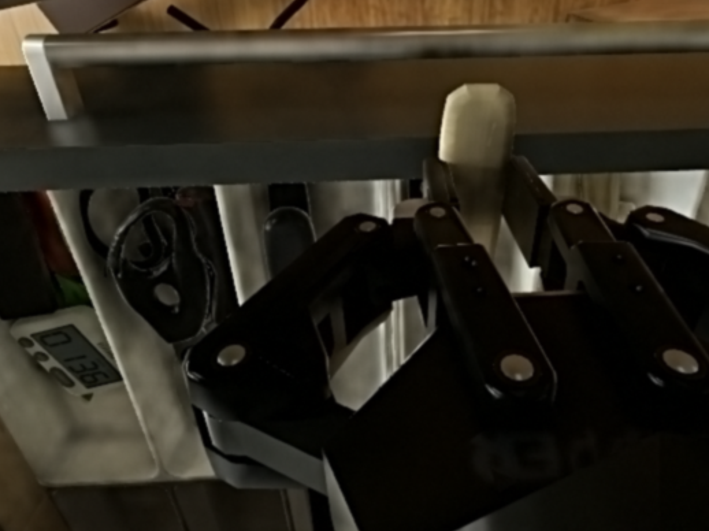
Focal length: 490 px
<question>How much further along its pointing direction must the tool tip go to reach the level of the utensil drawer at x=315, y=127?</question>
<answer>Something like 4.5 centimeters.</answer>
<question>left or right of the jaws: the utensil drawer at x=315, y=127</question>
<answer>Confirmed: left.</answer>
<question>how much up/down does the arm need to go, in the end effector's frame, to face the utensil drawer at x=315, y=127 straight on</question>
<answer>Around 0.6 centimeters up, I think.</answer>
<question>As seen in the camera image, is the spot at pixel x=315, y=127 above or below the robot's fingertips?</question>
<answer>In the camera image, the spot at pixel x=315, y=127 is above the robot's fingertips.</answer>
